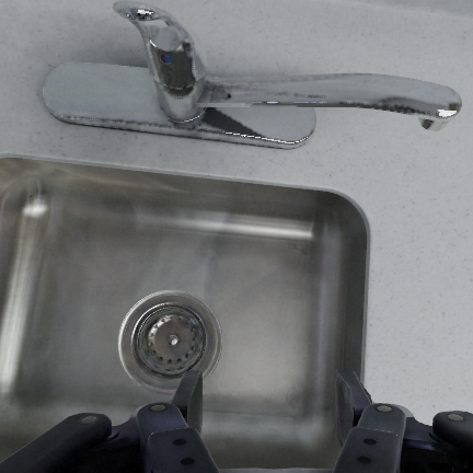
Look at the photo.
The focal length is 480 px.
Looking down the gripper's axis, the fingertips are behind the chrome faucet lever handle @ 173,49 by seventeen centimetres.
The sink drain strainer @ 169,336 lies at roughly sixty centimetres from the camera.
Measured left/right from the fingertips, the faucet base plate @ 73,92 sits seventeen centimetres to the left.
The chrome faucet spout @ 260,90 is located twenty-six centimetres from the end effector's fingertips.
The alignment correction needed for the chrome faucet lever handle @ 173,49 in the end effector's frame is seven centimetres to the left and nineteen centimetres up.
